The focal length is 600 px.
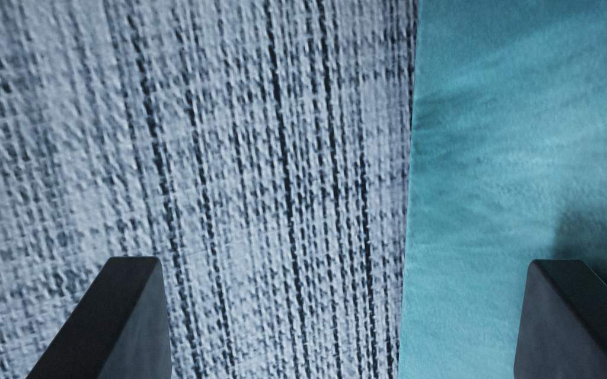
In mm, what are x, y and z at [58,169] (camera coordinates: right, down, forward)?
(-47, -4, 115)

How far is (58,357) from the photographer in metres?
0.062

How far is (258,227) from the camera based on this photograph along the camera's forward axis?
5.34 inches

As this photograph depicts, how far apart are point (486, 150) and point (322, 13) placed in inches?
1.86

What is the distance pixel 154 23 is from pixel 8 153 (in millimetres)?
36

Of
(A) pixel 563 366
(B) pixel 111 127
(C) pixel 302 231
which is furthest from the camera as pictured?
(C) pixel 302 231

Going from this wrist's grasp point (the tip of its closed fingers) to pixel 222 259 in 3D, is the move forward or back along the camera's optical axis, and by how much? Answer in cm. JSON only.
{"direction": "forward", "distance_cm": 4.2}

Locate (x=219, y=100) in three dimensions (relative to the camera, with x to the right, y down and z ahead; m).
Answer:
(-0.017, -0.018, 0.124)

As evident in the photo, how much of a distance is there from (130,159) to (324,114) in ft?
0.139

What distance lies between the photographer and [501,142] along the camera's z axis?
97mm

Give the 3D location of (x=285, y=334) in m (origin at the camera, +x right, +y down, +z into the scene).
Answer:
(-0.004, 0.036, 0.147)

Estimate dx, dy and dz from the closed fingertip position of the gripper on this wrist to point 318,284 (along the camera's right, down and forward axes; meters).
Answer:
(-0.002, 0.005, 0.053)

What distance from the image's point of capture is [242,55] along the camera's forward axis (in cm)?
12.3

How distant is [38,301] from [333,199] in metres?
0.067

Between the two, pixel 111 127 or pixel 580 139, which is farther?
pixel 111 127

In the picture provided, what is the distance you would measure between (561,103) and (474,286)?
0.038 metres

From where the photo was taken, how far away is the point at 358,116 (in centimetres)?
13.5

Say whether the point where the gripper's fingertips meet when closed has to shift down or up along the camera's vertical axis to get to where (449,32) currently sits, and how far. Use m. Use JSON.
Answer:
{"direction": "up", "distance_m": 0.045}

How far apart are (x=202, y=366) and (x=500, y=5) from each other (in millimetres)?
100

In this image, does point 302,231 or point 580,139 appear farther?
point 302,231

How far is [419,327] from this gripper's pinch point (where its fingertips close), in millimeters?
39

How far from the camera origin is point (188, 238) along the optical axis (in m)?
0.130

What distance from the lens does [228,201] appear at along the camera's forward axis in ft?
0.430

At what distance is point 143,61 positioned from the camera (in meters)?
0.115

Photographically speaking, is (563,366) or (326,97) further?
(326,97)

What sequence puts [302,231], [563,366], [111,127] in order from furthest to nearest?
1. [302,231]
2. [111,127]
3. [563,366]

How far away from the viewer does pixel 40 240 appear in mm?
118
